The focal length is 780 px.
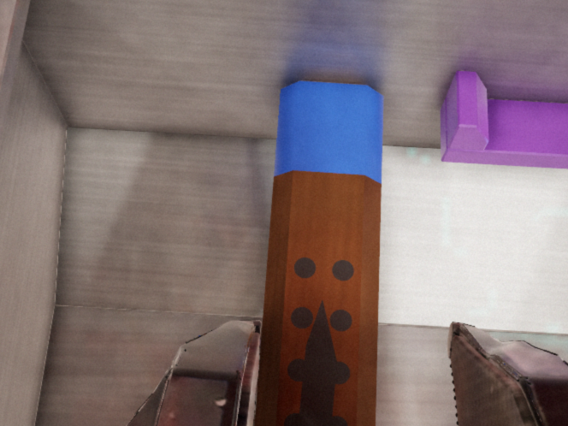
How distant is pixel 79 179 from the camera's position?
14.7 centimetres

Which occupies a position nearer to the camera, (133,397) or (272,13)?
(272,13)

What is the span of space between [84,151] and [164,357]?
0.137 feet

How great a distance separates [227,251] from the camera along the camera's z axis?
0.479 feet

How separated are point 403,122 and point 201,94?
0.036 m

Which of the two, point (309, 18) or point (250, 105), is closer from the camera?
point (309, 18)

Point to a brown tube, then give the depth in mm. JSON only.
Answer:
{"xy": [333, 250], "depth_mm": 115}

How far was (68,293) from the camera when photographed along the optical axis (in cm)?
14.6

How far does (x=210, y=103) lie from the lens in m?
0.136

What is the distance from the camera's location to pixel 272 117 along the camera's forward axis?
0.140 m

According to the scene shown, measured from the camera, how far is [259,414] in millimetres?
109

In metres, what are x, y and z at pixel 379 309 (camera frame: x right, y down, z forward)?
(0.018, 0.018, 0.145)

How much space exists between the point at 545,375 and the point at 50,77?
0.305 feet

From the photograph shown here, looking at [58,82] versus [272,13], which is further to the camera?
[58,82]

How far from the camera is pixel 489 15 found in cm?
10.9

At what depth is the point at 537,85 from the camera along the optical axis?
125 millimetres

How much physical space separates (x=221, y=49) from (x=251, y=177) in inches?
1.28

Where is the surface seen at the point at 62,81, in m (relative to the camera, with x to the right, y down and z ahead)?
(-0.038, -0.022, 0.132)
